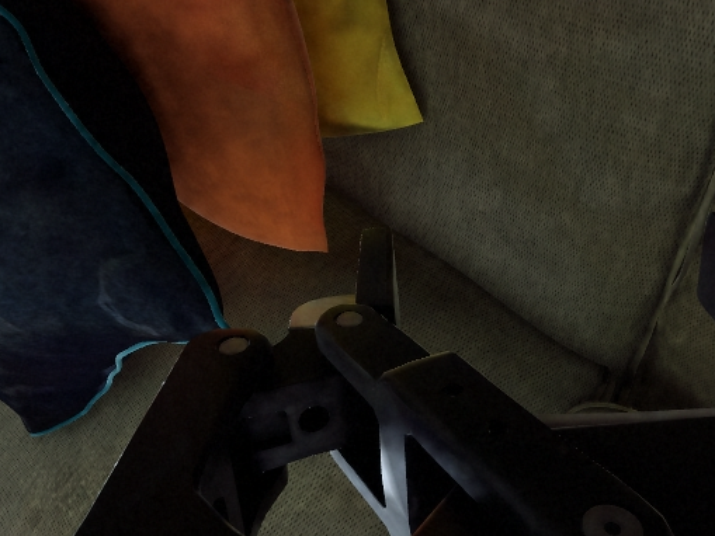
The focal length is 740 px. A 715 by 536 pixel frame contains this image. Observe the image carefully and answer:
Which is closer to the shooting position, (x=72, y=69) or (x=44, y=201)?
(x=44, y=201)

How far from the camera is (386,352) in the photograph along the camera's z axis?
11.0cm

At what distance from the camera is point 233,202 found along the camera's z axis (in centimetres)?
58.0

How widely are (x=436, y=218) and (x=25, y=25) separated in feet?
1.101

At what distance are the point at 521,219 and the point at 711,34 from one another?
0.191m

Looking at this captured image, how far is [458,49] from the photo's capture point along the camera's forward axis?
1.675 ft

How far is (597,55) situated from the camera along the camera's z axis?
436mm

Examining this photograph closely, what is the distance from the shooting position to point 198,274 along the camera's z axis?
1.236 ft

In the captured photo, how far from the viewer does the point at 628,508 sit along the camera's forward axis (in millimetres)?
74

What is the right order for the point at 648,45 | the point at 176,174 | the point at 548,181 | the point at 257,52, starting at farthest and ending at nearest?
the point at 176,174 → the point at 548,181 → the point at 257,52 → the point at 648,45

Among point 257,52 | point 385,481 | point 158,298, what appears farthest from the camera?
point 257,52

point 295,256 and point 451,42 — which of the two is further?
point 295,256

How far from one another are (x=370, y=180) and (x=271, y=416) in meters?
0.558

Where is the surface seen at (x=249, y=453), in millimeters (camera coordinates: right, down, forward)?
(-17, 29, 117)

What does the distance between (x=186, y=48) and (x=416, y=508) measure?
1.379ft

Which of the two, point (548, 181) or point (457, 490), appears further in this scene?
point (548, 181)

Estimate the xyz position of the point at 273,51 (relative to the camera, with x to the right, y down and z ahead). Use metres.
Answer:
(-0.054, -0.140, 0.480)

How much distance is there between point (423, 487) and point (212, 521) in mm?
32

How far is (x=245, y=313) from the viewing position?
0.630 m

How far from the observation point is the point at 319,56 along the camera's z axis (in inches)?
22.34

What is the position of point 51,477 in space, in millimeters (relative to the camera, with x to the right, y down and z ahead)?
(-265, 182, 644)

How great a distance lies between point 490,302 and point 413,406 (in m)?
0.523

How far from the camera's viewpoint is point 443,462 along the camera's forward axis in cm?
8.8
